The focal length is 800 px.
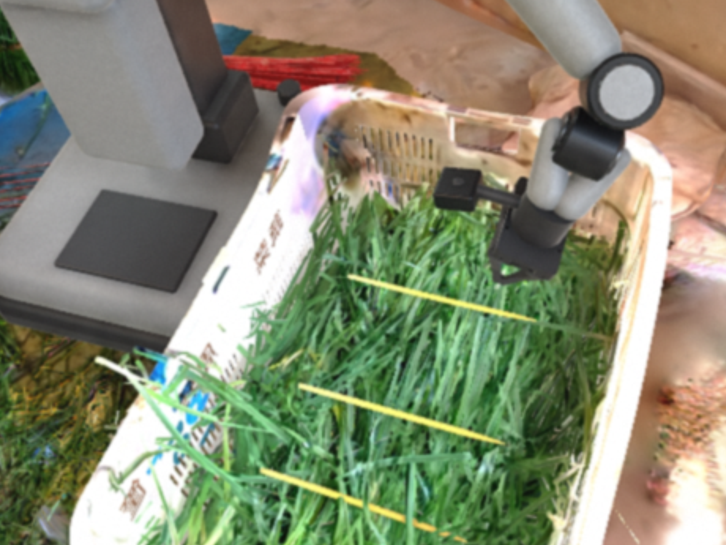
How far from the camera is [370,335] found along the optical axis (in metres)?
0.985

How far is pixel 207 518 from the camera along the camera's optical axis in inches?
35.13

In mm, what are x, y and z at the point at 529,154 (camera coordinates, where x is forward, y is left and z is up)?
(1033, -215, 153)

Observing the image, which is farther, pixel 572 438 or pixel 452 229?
pixel 452 229

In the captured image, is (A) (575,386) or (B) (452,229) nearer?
(A) (575,386)

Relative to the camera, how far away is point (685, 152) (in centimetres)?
136.2

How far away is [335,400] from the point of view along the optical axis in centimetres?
95.0

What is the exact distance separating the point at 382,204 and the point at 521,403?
0.379m

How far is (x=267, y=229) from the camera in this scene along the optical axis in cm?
98.8

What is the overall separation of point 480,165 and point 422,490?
1.479ft

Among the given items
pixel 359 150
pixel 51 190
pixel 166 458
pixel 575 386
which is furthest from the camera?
pixel 51 190

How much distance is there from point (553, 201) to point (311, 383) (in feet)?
1.259

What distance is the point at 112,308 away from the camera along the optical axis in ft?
3.750

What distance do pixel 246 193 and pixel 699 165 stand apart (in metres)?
0.764

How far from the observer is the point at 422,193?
1.108 metres

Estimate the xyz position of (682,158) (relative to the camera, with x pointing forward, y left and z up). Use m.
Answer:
(1.356, -0.545, 0.194)

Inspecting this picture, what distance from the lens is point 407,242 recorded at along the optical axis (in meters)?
1.070
